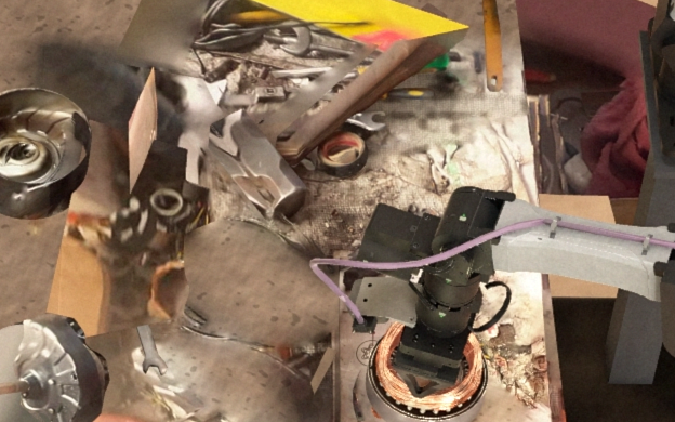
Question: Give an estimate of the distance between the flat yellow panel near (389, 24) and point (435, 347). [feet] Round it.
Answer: 2

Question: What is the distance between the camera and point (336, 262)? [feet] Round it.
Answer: 14

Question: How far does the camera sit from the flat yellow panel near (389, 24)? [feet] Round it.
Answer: 16

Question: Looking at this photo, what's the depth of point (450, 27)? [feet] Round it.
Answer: 16

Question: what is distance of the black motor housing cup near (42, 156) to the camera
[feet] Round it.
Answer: 16

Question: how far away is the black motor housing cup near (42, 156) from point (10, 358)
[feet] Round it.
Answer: 1

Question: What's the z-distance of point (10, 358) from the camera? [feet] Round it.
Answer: 15

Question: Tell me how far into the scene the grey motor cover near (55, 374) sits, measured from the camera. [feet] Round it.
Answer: 15

